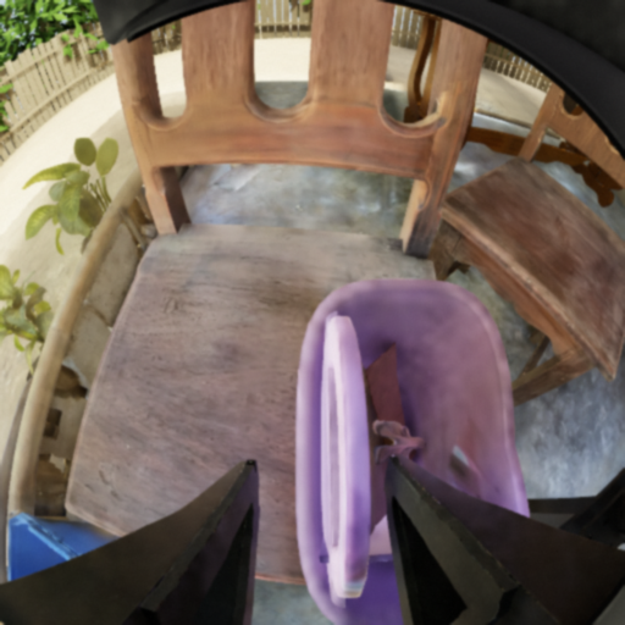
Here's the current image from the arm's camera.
**Question:** what's the forward distance to the flat brown strip seen at 385,404 from the fingertips along the gripper's axis
Measure in cm. Tell me briefly.
**Answer:** 13.7 centimeters along the approach axis.

**Question:** What advance is still needed to bring the fingertips level with the crumpled brown scrap seen at 394,430 in cm? Tell me briefly.
**Answer:** Something like 13.9 centimeters.

**Question:** Please estimate how far the point at 205,408 lies ahead of the gripper tips along its pointing axis. Measure in cm. Tell me briefly.
**Answer:** 19.2 centimeters from the fingertips.

